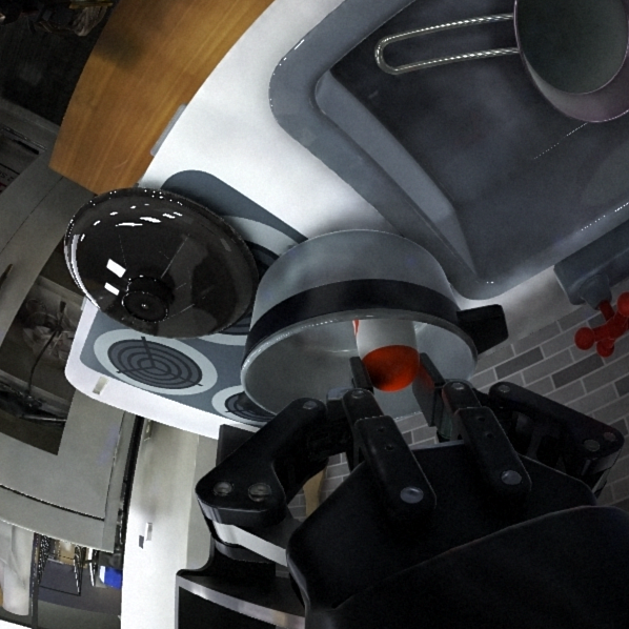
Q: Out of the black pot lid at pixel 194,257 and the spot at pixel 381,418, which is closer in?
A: spot at pixel 381,418
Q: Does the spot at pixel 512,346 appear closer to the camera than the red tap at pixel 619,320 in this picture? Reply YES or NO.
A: NO
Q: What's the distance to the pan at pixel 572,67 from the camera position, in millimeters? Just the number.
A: 131
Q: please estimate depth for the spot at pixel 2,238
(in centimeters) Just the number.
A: 54
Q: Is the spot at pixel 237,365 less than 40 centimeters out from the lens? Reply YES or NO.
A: YES
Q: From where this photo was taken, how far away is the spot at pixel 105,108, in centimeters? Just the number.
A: 52
